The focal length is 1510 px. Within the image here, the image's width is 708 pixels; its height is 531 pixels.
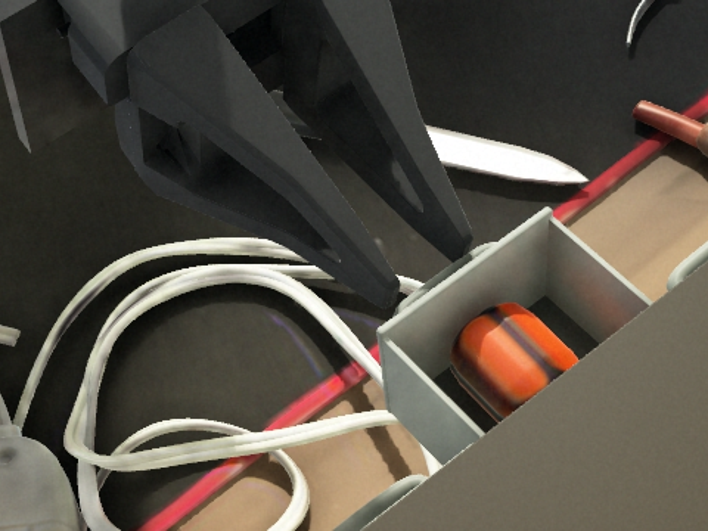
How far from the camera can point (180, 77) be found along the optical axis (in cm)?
33.4

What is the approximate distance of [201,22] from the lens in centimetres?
33.6

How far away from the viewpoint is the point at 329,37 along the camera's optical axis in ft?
1.17

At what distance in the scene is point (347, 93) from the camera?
15.54 inches

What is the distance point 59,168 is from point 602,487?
1.044ft

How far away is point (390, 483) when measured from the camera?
484mm

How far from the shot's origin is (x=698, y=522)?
30.0 cm

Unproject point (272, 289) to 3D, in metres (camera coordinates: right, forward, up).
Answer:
(-0.029, 0.528, -0.008)

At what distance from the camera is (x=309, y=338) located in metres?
0.52

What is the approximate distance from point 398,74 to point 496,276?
0.172 ft

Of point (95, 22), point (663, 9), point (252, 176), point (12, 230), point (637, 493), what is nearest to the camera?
point (637, 493)

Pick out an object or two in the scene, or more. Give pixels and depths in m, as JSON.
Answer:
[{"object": "knife", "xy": [512, 157], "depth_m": 0.548}, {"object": "white cord", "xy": [0, 496], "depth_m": 0.464}, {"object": "coiled white cable", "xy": [294, 516], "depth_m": 0.472}]

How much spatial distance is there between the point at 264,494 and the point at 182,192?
14.0 centimetres

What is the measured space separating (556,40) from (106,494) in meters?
0.25

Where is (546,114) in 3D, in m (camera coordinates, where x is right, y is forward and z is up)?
(0.072, 0.565, 0.057)

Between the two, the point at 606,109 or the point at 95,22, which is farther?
the point at 606,109

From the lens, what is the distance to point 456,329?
14.12 inches

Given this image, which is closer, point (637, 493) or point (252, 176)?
point (637, 493)
